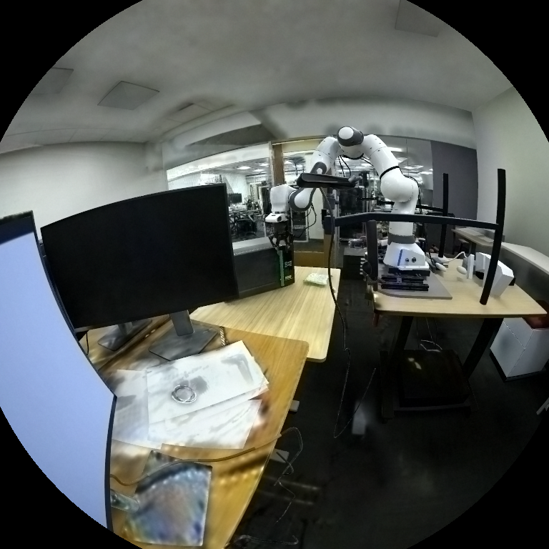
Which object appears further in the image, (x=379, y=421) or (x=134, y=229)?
(x=379, y=421)

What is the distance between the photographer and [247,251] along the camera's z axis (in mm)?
1073

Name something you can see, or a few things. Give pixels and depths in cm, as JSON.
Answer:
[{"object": "black monitor", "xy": [144, 271], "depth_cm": 51.1}, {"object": "paper sheet", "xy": [226, 364], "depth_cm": 57.5}]

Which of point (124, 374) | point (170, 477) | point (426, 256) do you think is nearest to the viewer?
point (170, 477)

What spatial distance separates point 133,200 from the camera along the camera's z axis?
440 mm

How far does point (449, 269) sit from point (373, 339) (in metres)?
0.990

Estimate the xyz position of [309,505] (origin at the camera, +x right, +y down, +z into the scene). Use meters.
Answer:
(0.164, 1.066, 0.534)

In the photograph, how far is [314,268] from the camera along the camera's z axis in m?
1.508

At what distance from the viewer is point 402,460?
0.642 meters

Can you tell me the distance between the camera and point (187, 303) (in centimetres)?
59.2

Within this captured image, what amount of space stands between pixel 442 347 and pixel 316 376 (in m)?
1.180

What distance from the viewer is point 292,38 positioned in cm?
99.3

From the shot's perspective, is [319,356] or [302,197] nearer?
[319,356]

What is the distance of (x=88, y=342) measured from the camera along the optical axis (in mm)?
618

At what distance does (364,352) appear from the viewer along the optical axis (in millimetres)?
1521

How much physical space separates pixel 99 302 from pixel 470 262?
151.3 centimetres

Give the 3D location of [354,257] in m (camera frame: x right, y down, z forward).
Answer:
(1.092, -0.230, 2.729)

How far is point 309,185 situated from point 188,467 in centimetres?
69.7
